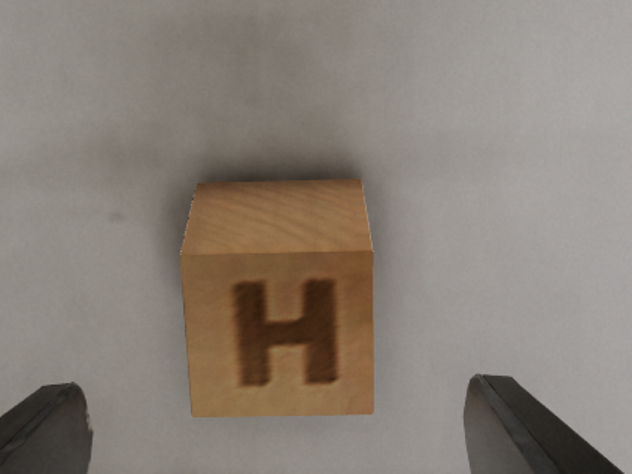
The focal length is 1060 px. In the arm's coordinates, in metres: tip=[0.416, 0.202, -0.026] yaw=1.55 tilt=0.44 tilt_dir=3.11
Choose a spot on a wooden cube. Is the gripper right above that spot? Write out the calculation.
Wooden cube: pixel (249, 348)
Spot straight below the gripper: (274, 271)
Gap right in the image: about -0.005 m
Gap up in the image: about -0.013 m
Image right, in the arm's axes = (cos(yaw), sin(yaw)) = (cos(1.55), sin(1.55)) = (0.021, 1.000)
Image up, in the arm's axes = (-sin(yaw), cos(yaw)) = (-1.000, 0.021)
Move = gap right * image right + gap up * image up = -0.005 * (0.021, 1.000) + (-0.013) * (-1.000, 0.021) = (0.013, -0.005) m
New position = tip + move = (0.416, 0.202) + (0.013, -0.005) = (0.429, 0.197) m
Length of the move = sqrt(0.013^2 + (-0.005)^2) = 0.014 m
Lined up (within 0.02 m)? 0.014 < 0.02, so yes
